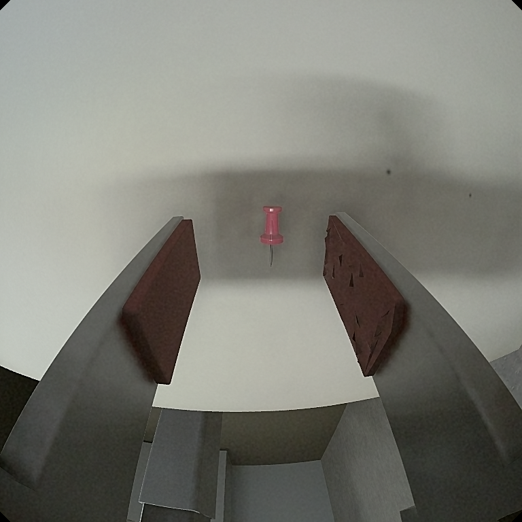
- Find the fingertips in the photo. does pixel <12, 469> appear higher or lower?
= lower
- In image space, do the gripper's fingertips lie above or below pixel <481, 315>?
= above
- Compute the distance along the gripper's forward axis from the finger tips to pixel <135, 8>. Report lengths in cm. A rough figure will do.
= 3
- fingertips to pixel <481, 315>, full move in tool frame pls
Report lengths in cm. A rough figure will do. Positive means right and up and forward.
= (+15, -6, +1)
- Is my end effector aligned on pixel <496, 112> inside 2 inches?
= no
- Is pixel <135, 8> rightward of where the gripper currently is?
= no
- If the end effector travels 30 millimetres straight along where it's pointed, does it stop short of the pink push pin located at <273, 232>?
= no
